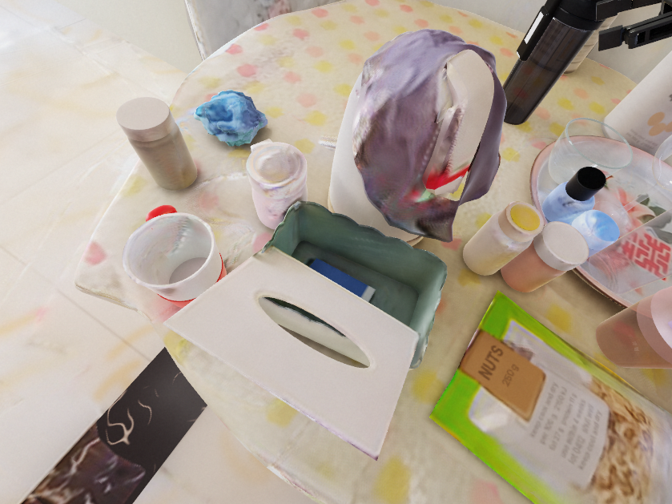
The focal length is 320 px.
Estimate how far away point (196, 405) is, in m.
0.935
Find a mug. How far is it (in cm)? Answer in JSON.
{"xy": [165, 263], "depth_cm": 33.8}
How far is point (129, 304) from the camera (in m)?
0.340
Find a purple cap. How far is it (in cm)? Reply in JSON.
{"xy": [380, 135], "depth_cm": 26.7}
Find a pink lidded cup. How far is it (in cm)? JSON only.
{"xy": [635, 328], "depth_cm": 33.5}
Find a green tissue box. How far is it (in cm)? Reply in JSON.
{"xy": [214, 316], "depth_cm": 23.1}
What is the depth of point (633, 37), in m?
0.313
